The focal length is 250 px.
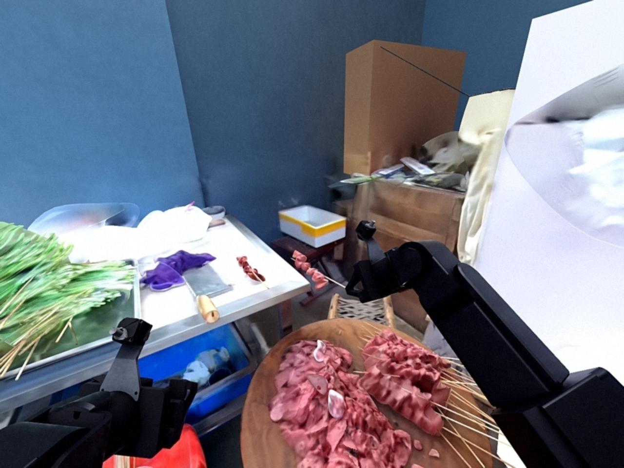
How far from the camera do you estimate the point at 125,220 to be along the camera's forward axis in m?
1.00

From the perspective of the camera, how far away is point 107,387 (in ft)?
0.92

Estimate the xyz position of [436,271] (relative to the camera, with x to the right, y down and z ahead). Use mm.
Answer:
(167, 51, 337)

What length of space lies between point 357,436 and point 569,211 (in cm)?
67.6

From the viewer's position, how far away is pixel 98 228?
782 millimetres

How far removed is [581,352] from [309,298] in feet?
3.40

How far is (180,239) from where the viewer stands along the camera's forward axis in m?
0.94

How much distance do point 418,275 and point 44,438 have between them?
1.327 feet

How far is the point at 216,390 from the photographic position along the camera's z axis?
712 millimetres

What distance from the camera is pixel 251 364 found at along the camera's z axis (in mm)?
787

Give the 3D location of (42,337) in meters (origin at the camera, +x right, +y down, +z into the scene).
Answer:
(-0.486, 0.187, 0.454)

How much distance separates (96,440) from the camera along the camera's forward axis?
21.3 cm

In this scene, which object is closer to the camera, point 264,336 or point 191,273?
point 191,273

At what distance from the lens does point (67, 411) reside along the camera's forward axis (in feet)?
0.77

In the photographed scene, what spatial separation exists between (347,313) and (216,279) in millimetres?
510

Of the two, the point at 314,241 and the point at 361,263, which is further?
the point at 314,241

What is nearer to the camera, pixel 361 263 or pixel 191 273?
pixel 361 263

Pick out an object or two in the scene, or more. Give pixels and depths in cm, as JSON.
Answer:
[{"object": "meat skewer", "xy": [317, 275], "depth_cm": 58.1}, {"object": "plastic bag", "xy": [603, 144], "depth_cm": 52.1}, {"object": "green onions", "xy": [62, 312], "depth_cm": 43.5}]
